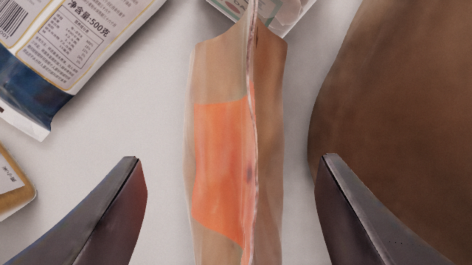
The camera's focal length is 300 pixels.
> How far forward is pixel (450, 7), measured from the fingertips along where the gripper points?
0.047 m ahead.
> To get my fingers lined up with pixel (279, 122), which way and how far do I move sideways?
Roughly 0.025 m right for pixel (279, 122).
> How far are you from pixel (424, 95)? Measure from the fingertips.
Distance is 0.086 m.
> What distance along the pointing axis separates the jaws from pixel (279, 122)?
Roughly 0.052 m.
